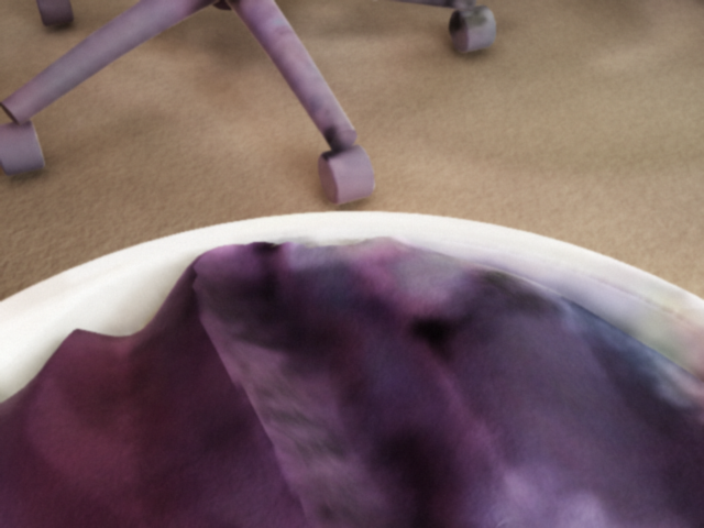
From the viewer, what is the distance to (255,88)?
117.1 centimetres

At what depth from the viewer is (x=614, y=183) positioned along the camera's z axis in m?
0.995

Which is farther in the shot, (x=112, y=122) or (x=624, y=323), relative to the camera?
(x=112, y=122)

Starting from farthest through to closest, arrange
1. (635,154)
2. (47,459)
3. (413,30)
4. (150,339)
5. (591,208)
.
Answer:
(413,30) > (635,154) > (591,208) > (150,339) > (47,459)

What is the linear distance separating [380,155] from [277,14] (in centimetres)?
20.8

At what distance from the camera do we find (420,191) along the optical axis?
3.241ft

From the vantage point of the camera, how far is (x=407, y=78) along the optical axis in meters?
1.185

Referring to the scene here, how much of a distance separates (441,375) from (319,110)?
0.661m

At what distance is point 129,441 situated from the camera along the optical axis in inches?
12.01

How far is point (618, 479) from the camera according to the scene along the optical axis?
294 mm

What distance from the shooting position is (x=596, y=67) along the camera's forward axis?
120.0 centimetres

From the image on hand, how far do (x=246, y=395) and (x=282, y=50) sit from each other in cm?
75.4

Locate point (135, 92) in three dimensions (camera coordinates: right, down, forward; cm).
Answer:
(-29.6, -23.4, 116.7)

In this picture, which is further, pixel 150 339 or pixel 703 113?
pixel 703 113

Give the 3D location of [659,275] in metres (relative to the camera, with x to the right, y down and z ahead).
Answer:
(0.316, 0.012, 0.875)

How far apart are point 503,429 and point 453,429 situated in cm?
1.8

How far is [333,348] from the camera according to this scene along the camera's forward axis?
0.345 meters

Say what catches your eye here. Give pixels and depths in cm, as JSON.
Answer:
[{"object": "office chair", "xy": [273, 29], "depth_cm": 100.5}]
